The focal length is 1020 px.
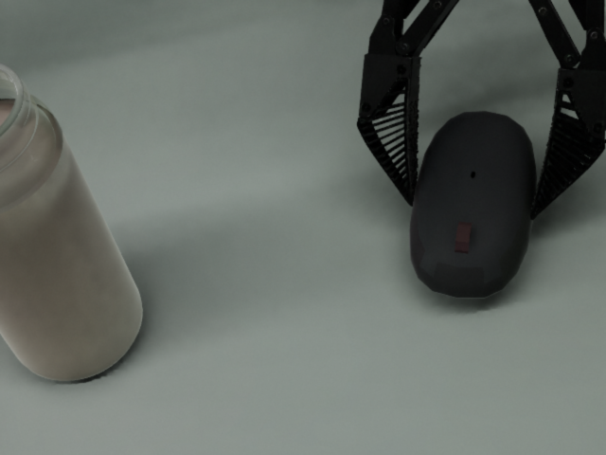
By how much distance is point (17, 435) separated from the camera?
1.663 feet

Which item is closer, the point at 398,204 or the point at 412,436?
the point at 412,436

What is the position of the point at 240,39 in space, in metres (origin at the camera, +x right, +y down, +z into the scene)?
(-0.041, -0.122, 0.664)

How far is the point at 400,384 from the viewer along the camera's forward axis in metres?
0.494

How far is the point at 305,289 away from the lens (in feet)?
1.758

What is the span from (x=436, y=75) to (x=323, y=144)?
3.30 inches

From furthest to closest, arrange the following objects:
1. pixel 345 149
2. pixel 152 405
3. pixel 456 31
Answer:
pixel 456 31 → pixel 345 149 → pixel 152 405

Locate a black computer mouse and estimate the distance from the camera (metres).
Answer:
(488, 240), 0.491 metres

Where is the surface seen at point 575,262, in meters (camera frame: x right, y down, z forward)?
(0.139, 0.018, 0.522)

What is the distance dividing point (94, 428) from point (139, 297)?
0.234 ft

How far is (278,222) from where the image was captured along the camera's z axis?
566 millimetres

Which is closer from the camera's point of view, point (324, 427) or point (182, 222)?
point (324, 427)

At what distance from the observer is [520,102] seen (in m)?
0.595

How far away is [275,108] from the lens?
62.1 centimetres

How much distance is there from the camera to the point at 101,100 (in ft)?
2.124

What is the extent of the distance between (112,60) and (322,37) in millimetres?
139

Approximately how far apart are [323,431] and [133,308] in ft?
0.377

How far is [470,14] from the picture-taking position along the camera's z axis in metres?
0.647
